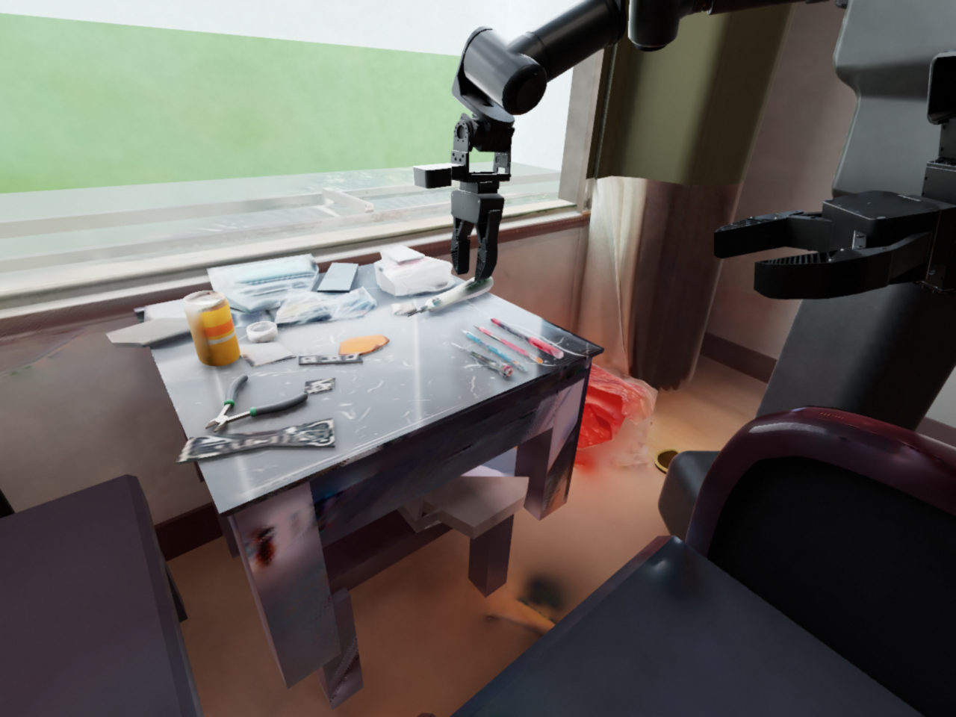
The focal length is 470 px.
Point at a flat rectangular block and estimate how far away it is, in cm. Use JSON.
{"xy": [340, 278], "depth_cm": 92.1}
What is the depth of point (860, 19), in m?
0.602
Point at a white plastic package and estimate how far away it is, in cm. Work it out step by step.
Location: (399, 278)
Opposite edges: (376, 277), (451, 274)
Apparent size = sqrt((451 - 376)^2 + (277 - 274)^2) = 75 px
True size: about 14.7 cm
Distance = focal length * true size / apparent size = 470 * 14.7 / 75 = 92.1 cm
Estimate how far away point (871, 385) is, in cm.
64.9
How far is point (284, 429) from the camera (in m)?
0.542
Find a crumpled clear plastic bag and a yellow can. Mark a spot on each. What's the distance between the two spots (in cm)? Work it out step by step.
Crumpled clear plastic bag: pixel (309, 311), depth: about 79.3 cm
Yellow can: pixel (207, 324), depth: about 62.4 cm
Offset across the image: about 8.2 cm
Depth offset = 79.3 - 62.4 = 16.9 cm
Straight-line distance = sqrt(offset across the image^2 + depth offset^2) = sqrt(8.2^2 + 16.9^2) = 18.8 cm
